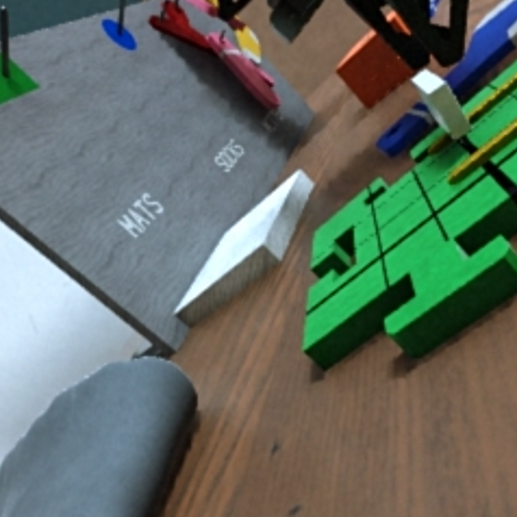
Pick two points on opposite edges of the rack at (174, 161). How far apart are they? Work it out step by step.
Physical span ≈ 30.1 cm
Edges: (0, 24), (267, 271)
Span in the image = √((267 - 0)² + (271 - 24)²) = 364 px
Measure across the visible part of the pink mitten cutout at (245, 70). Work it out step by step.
Physical span ≈ 14.3 cm
Edges: (211, 32), (277, 106)
Span in the image = √((277 - 211)² + (106 - 32)²) = 99 px
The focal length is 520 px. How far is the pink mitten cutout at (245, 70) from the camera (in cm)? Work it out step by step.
Depth = focal length × physical span / span in the image = 520 × 14.3 / 99 = 75.1 cm
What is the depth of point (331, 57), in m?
1.360
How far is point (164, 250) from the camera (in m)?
0.477
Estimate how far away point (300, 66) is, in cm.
138.2
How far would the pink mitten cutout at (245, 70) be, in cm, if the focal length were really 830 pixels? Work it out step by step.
Depth = focal length × physical span / span in the image = 830 × 14.3 / 99 = 119.9 cm
